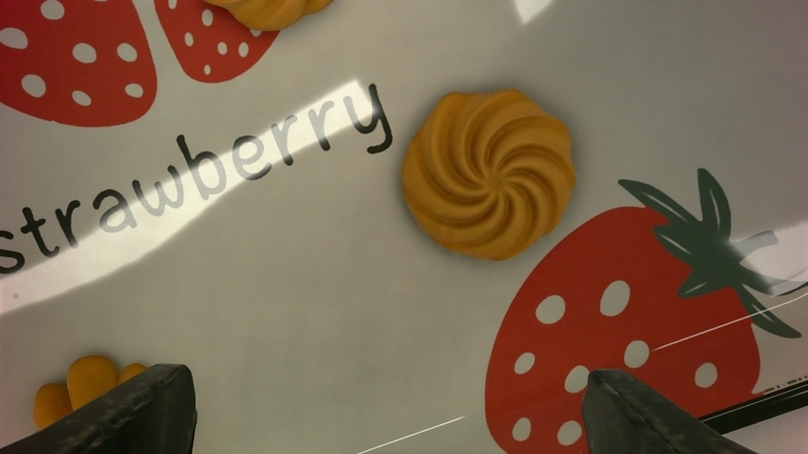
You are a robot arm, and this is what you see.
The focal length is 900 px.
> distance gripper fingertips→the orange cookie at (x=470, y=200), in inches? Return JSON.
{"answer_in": 3}
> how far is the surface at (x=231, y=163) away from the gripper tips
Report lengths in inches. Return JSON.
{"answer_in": 4}
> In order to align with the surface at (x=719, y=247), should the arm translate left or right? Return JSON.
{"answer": "right"}
